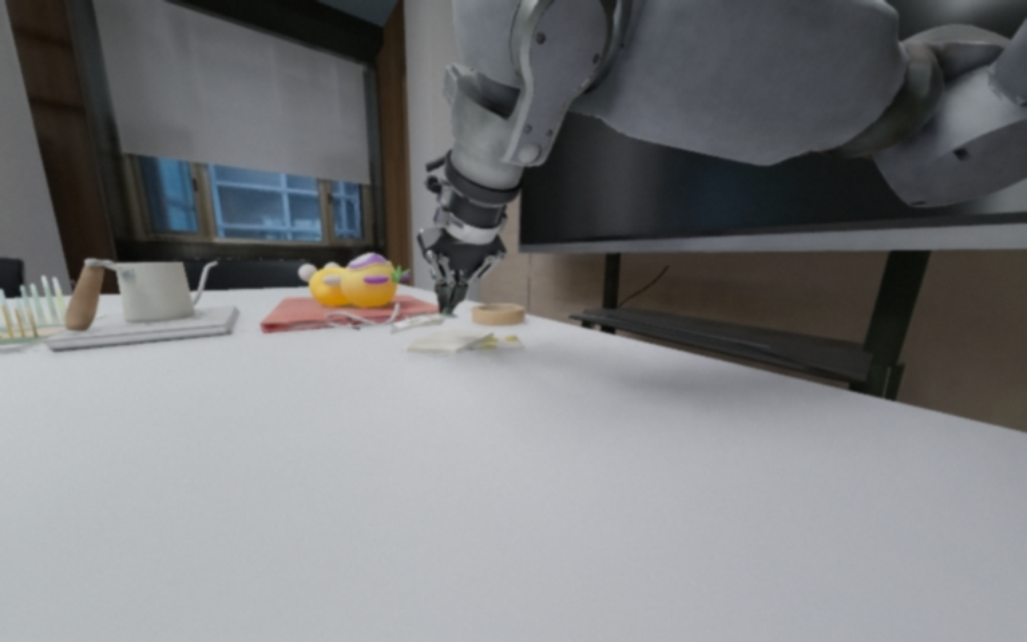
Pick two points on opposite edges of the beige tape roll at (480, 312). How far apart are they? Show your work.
Physical span ≈ 9.6 cm
Edges: (472, 314), (525, 314)
Span in pixels = 525 − 472 = 53 px
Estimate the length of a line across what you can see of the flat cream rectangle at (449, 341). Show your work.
Physical span ≈ 8.9 cm
Edges: (416, 341), (485, 341)
Span in pixels = 485 − 416 = 69 px
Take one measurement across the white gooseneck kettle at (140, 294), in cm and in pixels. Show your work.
Physical span ≈ 9.0 cm
Edges: (140, 323), (141, 262)
Span in pixels = √((141 − 140)² + (323 − 262)²) = 61 px
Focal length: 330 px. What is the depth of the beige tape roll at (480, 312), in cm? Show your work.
Depth = focal length × physical span ÷ span in pixels = 330 × 9.6 ÷ 53 = 59.8 cm
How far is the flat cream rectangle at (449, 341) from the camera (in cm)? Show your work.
Depth = focal length × physical span ÷ span in pixels = 330 × 8.9 ÷ 69 = 42.6 cm
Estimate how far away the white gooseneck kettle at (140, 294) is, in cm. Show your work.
Depth = focal length × physical span ÷ span in pixels = 330 × 9.0 ÷ 61 = 48.7 cm
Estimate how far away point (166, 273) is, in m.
0.506
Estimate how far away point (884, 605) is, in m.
0.121
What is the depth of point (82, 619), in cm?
11.3
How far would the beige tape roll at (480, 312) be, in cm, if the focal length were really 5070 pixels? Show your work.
Depth = focal length × physical span ÷ span in pixels = 5070 × 9.6 ÷ 53 = 918.3 cm
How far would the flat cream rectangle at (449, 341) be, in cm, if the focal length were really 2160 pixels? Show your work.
Depth = focal length × physical span ÷ span in pixels = 2160 × 8.9 ÷ 69 = 278.6 cm
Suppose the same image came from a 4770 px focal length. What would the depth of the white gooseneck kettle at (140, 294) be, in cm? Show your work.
Depth = focal length × physical span ÷ span in pixels = 4770 × 9.0 ÷ 61 = 703.8 cm
